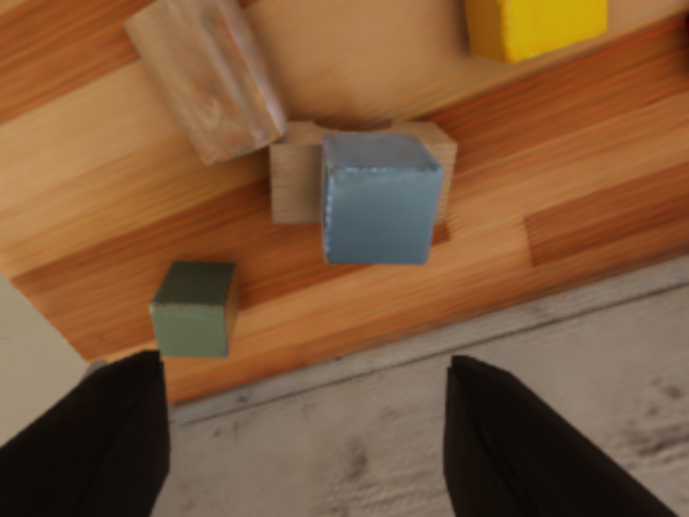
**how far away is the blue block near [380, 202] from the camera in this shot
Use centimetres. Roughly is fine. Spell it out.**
ten centimetres

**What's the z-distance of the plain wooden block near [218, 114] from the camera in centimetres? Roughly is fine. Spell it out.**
eleven centimetres

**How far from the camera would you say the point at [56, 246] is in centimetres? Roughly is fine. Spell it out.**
sixteen centimetres

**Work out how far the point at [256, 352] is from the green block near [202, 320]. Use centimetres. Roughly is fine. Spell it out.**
six centimetres

